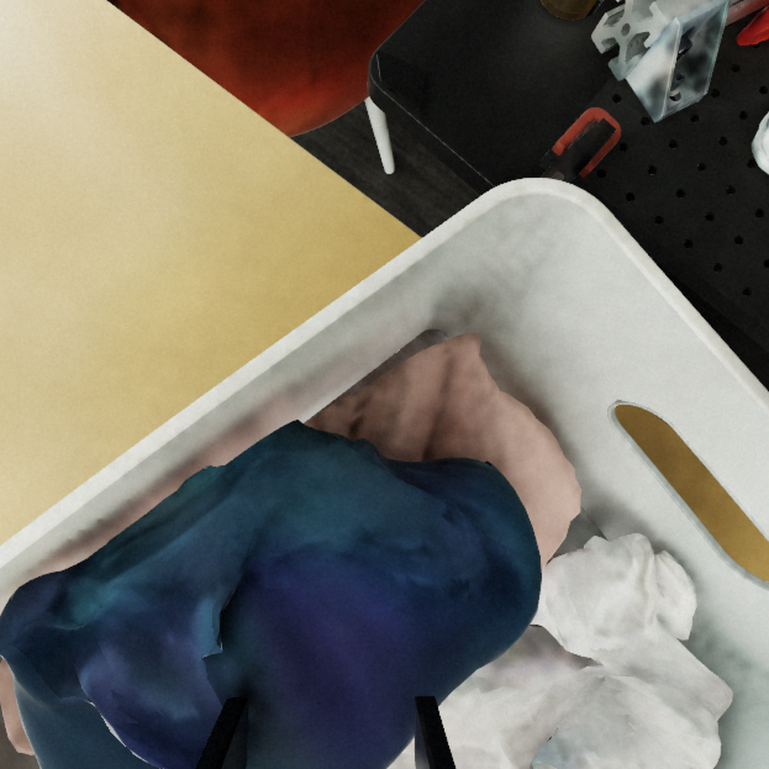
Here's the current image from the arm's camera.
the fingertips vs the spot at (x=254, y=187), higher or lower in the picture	lower
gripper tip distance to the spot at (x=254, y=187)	0.310 metres
